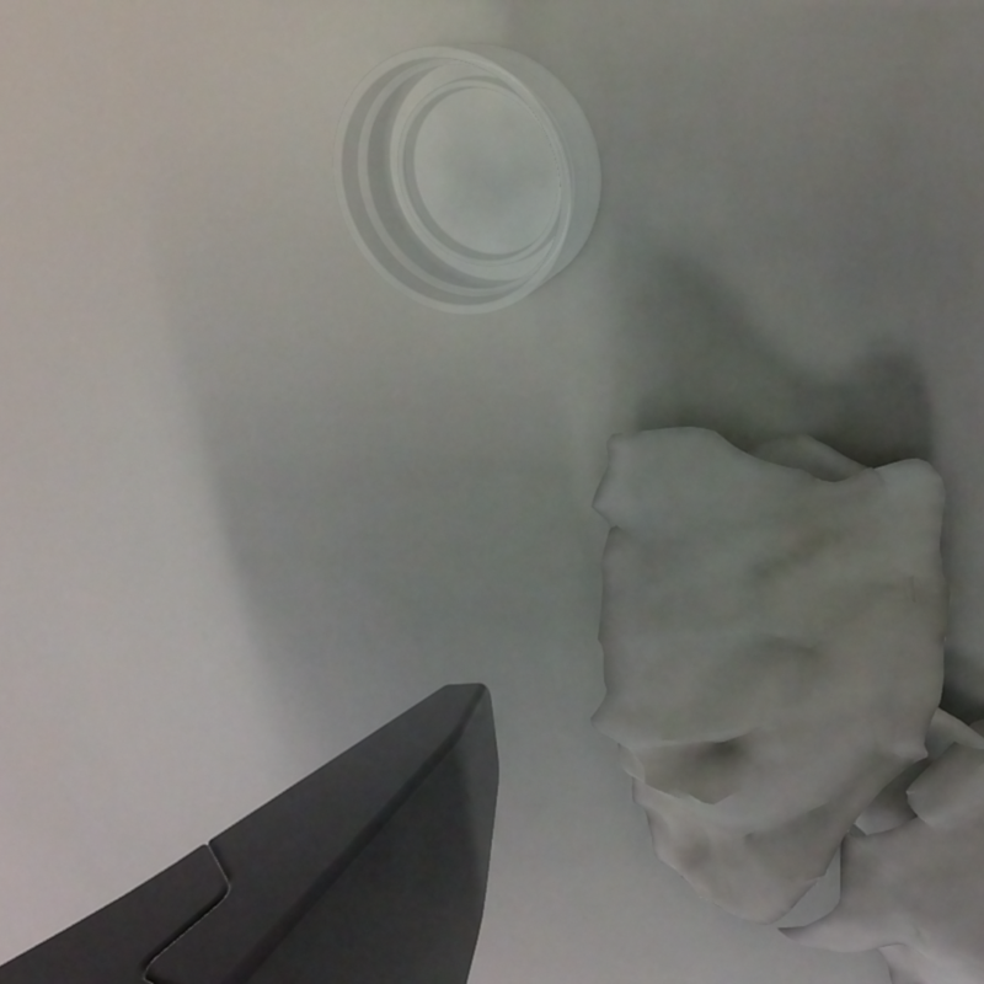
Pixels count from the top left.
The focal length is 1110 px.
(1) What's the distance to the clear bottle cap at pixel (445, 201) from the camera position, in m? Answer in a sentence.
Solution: Along the camera's viewing axis, the clear bottle cap at pixel (445, 201) is 0.140 m out.
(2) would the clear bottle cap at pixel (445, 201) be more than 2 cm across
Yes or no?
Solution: yes
